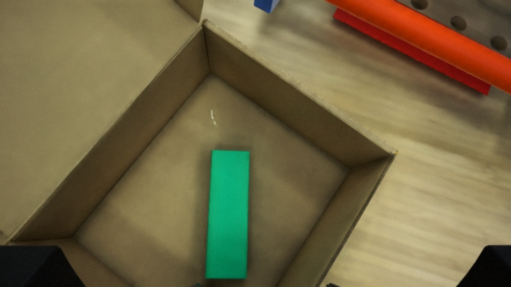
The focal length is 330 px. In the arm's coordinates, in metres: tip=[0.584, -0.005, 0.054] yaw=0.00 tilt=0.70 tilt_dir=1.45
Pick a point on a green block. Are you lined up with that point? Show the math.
Green block: pixel (225, 170)
Where the gripper would land if it went straight down: (249, 265)
Gap right in the picture ≈ -0.019 m
Gap up in the picture ≈ 0.068 m
Picture right, in the arm's axes = (cos(yaw), sin(yaw)) = (cos(0.00), sin(0.00)) = (1.000, 0.000)
Picture up, in the arm's axes = (-sin(yaw), cos(yaw)) = (0.000, 1.000)
Move = gap right × picture right + gap up × picture up = -0.019 × (1.000, 0.000) + 0.068 × (0.000, 1.000) = (-0.019, 0.068) m
New position = tip + move = (0.584, -0.005) + (-0.019, 0.068) = (0.565, 0.063) m
Length of the move = √((-0.019)² + 0.068²) = 0.071 m
Lined up (within 0.02 m)? 0.071 ≥ 0.02, so no
